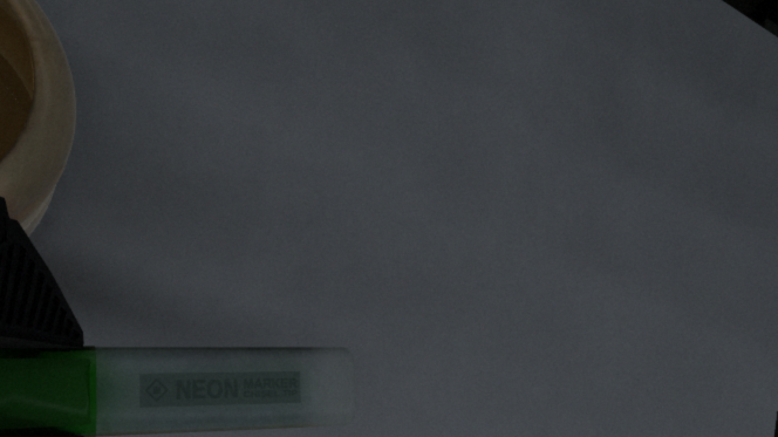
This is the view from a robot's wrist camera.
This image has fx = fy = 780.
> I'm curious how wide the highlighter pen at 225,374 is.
The highlighter pen at 225,374 is roughly 23 mm across.
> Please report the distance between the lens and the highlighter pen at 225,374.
In camera coordinates, the highlighter pen at 225,374 has a depth of 214 mm.
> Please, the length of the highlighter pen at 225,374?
In real life, the highlighter pen at 225,374 is about 73 mm long.
